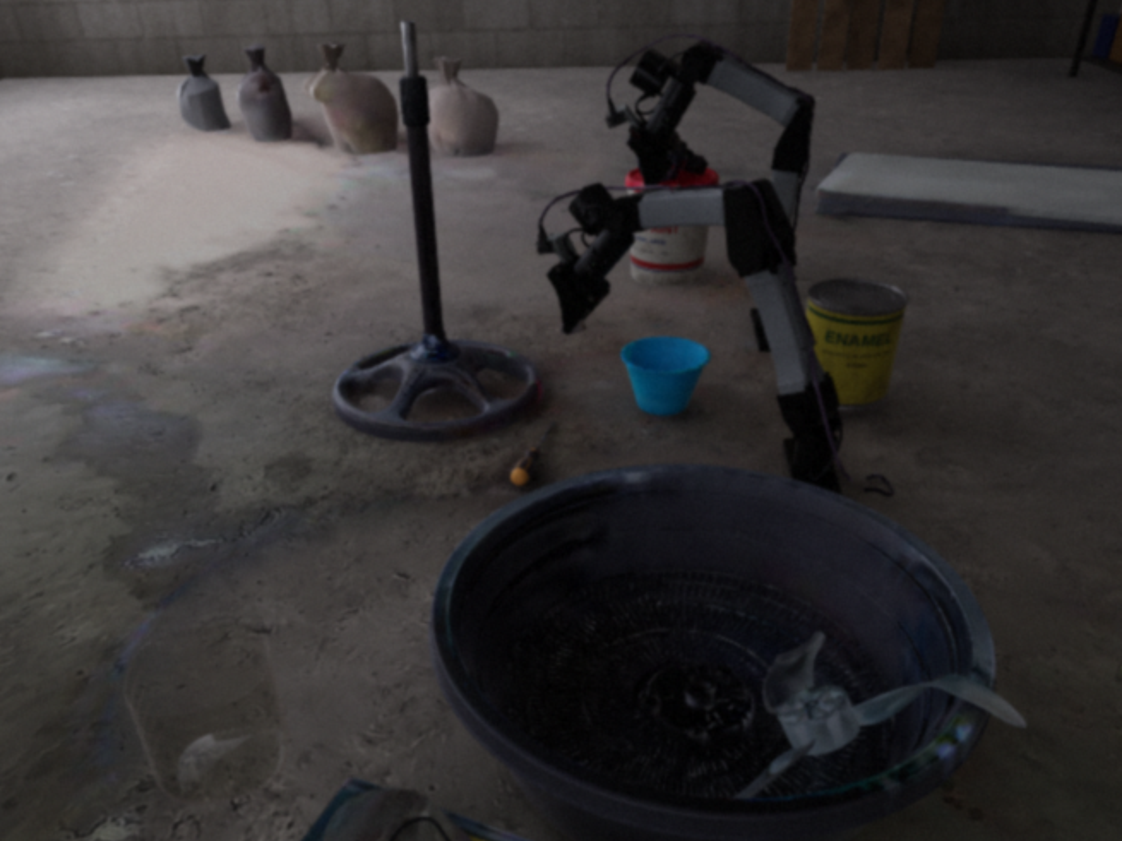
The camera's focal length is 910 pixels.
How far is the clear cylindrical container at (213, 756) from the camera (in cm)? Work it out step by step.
Real size ≈ 19.2 cm
Edge pixels: (186, 628), (229, 799)
Size in pixels = √((229 − 186)² + (799 − 628)²) = 176 px
Distance from the camera = focal length × real size / size in pixels = 910 × 19.2 / 176 = 99.3 cm
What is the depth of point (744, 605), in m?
1.19
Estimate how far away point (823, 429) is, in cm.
145.8
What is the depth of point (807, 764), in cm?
101.2
